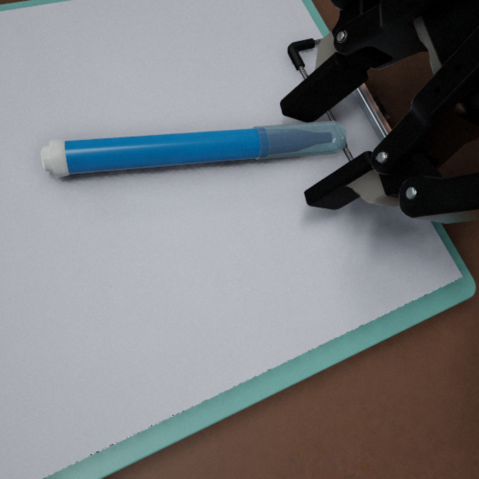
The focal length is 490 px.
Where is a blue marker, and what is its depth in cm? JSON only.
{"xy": [73, 157], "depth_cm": 20.4}
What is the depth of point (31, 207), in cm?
20.8
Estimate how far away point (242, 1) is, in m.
0.277
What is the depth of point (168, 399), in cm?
19.2
